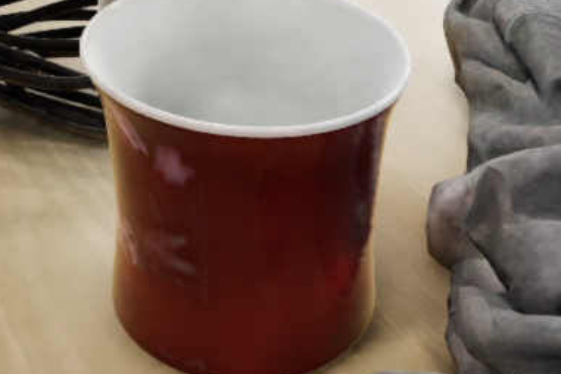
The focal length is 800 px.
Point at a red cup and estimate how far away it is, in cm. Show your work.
Location: (259, 221)
Endpoints: (110, 159), (375, 202)
Apparent size = √((375 − 110)² + (202 − 159)²) = 268 px
True size ≈ 7.7 cm
Distance = focal length × true size / apparent size = 800 × 7.7 / 268 = 23.0 cm
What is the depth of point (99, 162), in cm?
33.6
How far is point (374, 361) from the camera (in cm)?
26.5
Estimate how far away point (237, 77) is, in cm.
27.2
